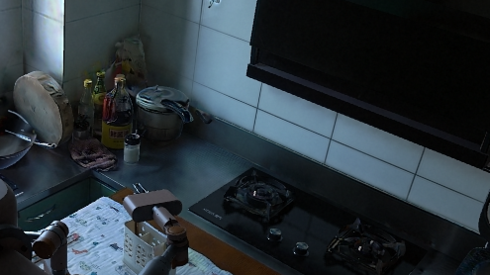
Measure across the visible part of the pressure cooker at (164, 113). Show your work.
True size ≈ 24.0 cm
Edge pixels: (164, 86), (164, 141)
Apparent size = 141 - 86 = 55 px
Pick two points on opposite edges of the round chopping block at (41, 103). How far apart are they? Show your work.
True size ≈ 30.5 cm
Edge pixels: (21, 76), (68, 139)
Apparent size = √((68 - 21)² + (139 - 76)²) = 79 px
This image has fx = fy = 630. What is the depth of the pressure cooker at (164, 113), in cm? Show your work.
Depth = focal length · true size / apparent size = 630 · 24.0 / 55 = 274.9 cm
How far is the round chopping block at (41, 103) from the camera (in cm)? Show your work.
Depth = focal length · true size / apparent size = 630 · 30.5 / 79 = 243.2 cm
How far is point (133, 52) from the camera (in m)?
2.73
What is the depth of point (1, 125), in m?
2.49
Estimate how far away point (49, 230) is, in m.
1.54
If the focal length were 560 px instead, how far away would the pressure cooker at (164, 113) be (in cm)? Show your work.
Depth = focal length · true size / apparent size = 560 · 24.0 / 55 = 244.4 cm
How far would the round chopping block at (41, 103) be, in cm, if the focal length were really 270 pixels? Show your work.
Depth = focal length · true size / apparent size = 270 · 30.5 / 79 = 104.2 cm
